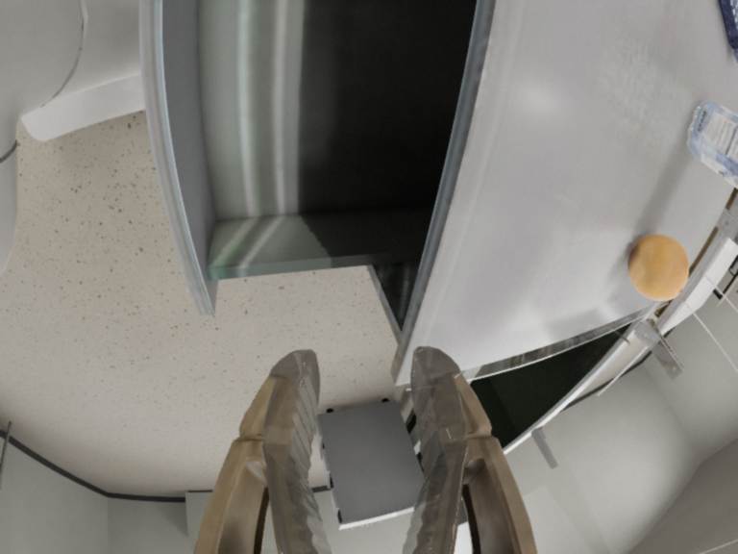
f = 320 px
**Question:** The spot at [151, 139] is how far from the camera, in inches? Answer in JSON.
**Answer:** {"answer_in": 7.3}

**Question:** The orange fruit near [661, 274] is how far from the camera, in inches? Answer in JSON.
**Answer:** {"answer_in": 8.4}

**Question:** The spot at [508, 101] is how far from the camera, in inches? Answer in JSON.
**Answer:** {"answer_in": 5.0}

**Question:** The spot at [535, 102] is how far from the camera, in inches? Answer in JSON.
**Answer:** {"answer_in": 5.1}

**Question:** The spot at [458, 151] is how far from the camera, in inches? Answer in JSON.
**Answer:** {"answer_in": 5.8}

**Question:** The spot at [581, 19] is how far from the camera, in inches? Answer in JSON.
**Answer:** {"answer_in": 3.9}

**Question:** What's the camera's distance to the spot at [359, 151], in inches? Answer in JSON.
**Answer:** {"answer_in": 14.3}

**Question:** How far into the scene is the spot at [151, 94], counting from the camera, in inches? Answer in JSON.
**Answer:** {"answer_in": 6.5}

